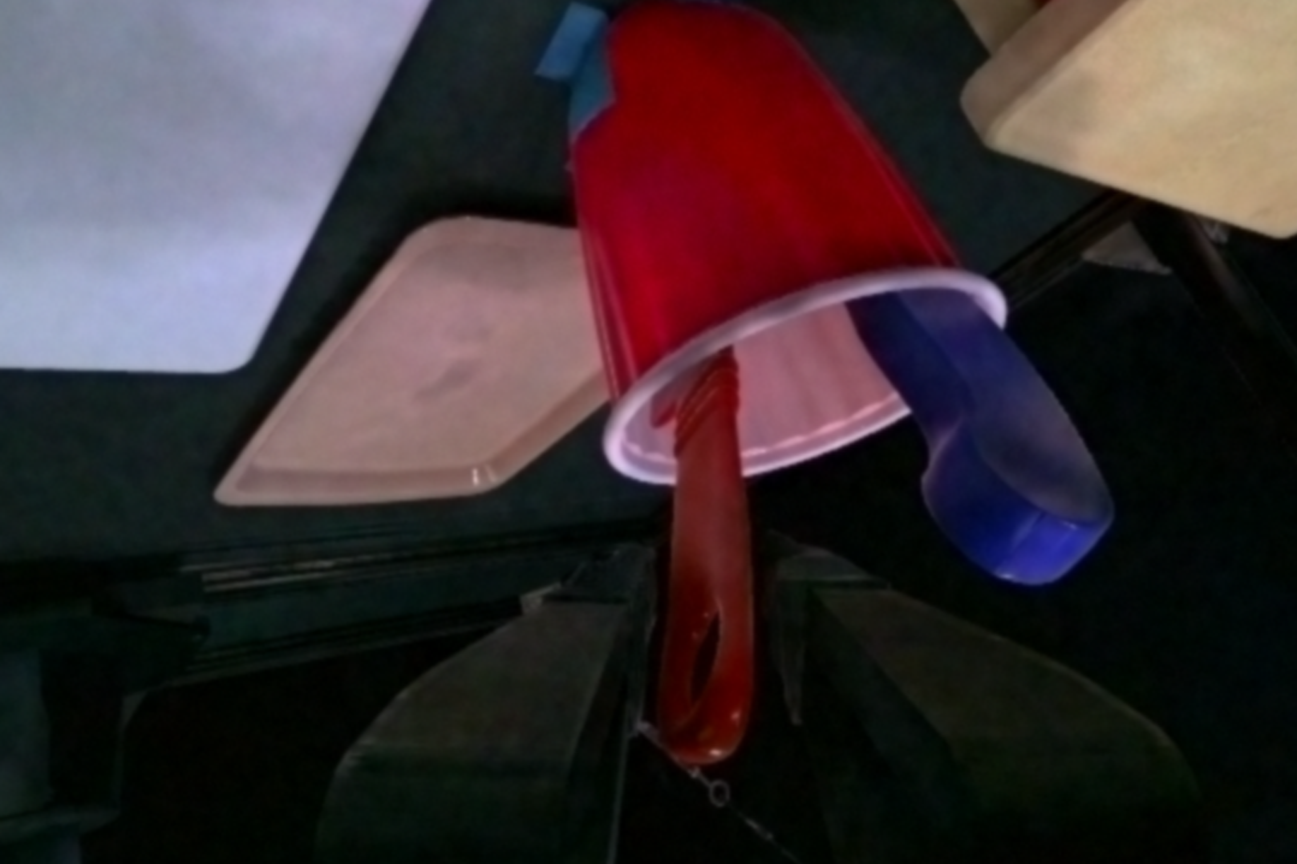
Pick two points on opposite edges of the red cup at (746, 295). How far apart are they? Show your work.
Real size ≈ 13.9 cm
Edges: (555, 35), (852, 440)
Size in the image = √((852 - 555)² + (440 - 35)²) = 502 px
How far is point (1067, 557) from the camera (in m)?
0.127
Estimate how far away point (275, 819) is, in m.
0.614
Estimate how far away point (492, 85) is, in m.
0.233
